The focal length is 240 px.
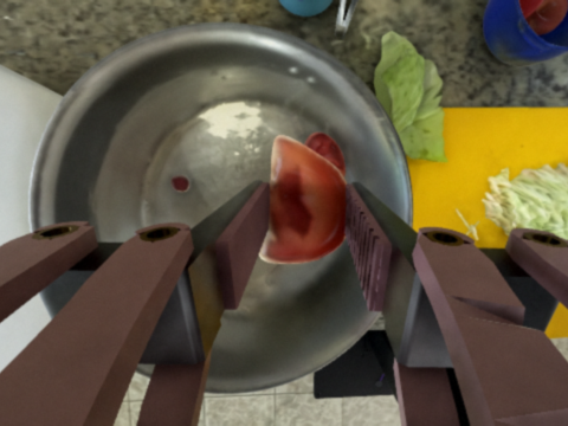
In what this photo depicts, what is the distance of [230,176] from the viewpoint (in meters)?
0.28

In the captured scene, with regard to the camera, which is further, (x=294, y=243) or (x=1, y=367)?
(x=1, y=367)

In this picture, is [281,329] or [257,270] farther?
[257,270]

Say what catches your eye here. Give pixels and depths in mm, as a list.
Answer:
- red tomato wedge (311, 182): 100 mm
- green cabbage leaf (411, 73): 212 mm

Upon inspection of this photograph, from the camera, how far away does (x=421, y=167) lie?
0.26m

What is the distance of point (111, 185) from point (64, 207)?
45mm

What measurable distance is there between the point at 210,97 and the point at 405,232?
24.4cm

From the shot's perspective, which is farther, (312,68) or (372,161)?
(372,161)

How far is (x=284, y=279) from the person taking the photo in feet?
0.93

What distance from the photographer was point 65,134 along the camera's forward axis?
0.17 meters

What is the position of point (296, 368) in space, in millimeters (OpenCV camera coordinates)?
(12, 118, 180)

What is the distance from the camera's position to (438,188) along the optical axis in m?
0.26

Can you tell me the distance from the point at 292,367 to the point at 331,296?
0.08m

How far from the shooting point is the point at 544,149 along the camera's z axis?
9.70 inches

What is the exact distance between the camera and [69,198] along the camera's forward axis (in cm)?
18.7

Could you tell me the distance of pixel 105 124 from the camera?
0.630 feet

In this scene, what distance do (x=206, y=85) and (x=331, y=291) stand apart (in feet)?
0.76

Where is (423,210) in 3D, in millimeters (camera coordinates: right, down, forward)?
(168, -3, 263)
